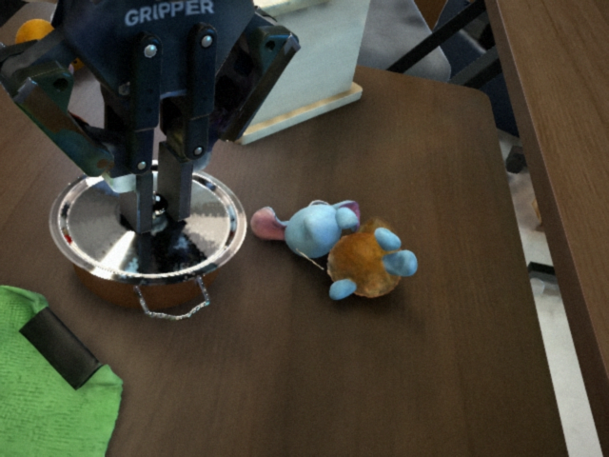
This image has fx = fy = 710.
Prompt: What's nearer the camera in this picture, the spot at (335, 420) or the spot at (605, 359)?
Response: spot at (605, 359)

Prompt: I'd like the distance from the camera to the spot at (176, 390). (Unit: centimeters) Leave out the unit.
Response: 36.6

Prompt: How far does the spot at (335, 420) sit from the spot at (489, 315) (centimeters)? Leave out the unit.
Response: 13.7

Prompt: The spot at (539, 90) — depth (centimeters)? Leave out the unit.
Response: 41.1

